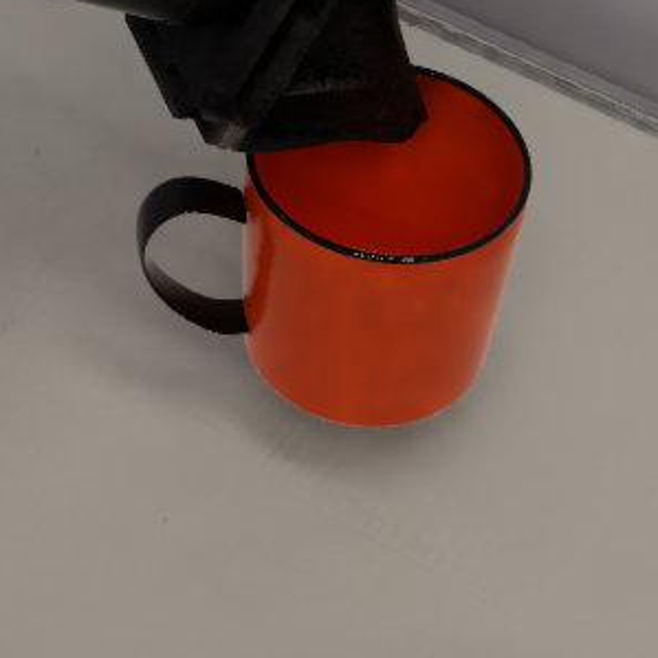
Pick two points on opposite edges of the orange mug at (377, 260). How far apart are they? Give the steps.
Real span ≈ 11.2 cm
Edge pixels: (222, 334), (529, 189)
Span in pixels = √((529 - 222)² + (334 - 189)²) = 340 px
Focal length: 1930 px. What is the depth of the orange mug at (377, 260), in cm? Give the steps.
Depth = focal length × real span / span in pixels = 1930 × 11.2 / 340 = 63.6 cm
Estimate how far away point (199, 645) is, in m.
0.63
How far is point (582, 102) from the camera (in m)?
0.84
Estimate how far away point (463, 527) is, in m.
0.67
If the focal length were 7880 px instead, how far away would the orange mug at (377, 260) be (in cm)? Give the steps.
Depth = focal length × real span / span in pixels = 7880 × 11.2 / 340 = 259.6 cm
